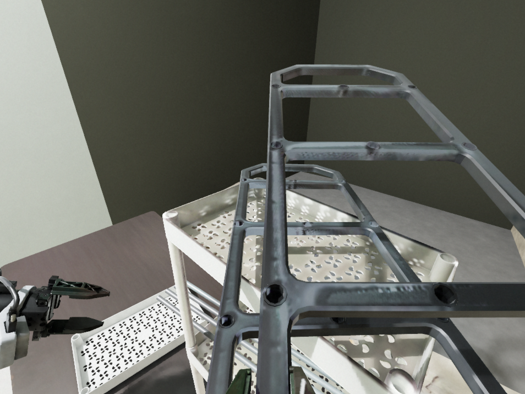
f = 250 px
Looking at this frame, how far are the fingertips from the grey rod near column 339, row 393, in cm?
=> 38.4 cm.
